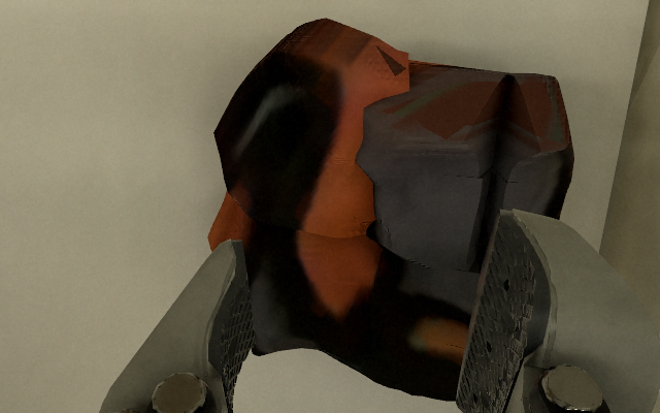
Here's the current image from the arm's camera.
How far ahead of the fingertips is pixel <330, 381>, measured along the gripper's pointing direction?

Roughly 2.4 inches.

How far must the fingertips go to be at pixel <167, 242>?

Roughly 5.8 inches.

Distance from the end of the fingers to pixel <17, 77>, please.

Roughly 7.3 inches.

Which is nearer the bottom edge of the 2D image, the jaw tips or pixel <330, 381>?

Pixel <330, 381>.

